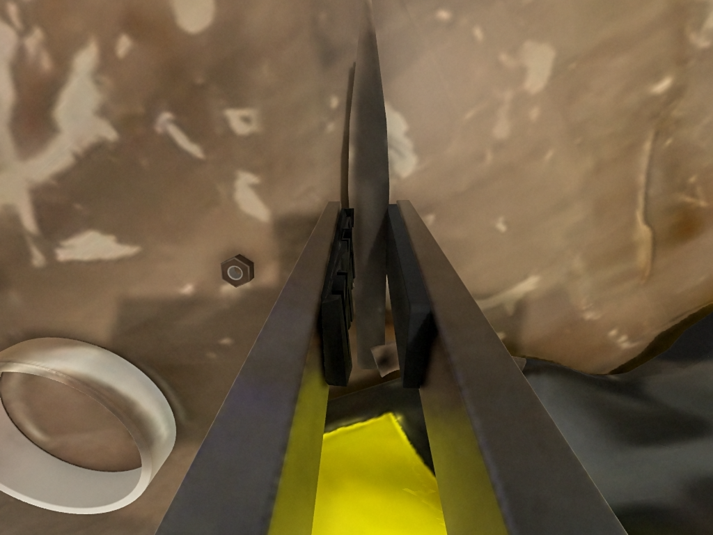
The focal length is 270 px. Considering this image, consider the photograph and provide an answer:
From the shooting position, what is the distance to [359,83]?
0.066 metres

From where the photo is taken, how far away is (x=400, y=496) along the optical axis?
11.1 cm

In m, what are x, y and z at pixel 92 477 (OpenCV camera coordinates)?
(-0.146, 0.116, 0.151)

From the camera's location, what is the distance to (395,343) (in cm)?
9.7

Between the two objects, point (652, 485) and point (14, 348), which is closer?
point (652, 485)

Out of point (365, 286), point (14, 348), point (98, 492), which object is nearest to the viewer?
point (365, 286)

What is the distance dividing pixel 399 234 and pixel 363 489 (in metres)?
0.118

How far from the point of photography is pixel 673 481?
0.094 metres

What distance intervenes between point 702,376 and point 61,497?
29.5 cm

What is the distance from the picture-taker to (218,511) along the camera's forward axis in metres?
0.019

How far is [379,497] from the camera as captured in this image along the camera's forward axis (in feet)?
0.376

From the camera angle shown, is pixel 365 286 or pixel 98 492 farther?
pixel 98 492

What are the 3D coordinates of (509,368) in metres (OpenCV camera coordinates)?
(0.016, 0.011, 0.029)

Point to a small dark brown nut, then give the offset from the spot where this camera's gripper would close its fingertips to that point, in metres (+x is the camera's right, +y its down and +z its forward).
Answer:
(248, 269), offset (-0.046, 0.011, 0.022)

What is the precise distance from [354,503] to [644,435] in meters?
0.116

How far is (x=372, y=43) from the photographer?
6.2cm

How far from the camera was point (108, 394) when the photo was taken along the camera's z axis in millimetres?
115
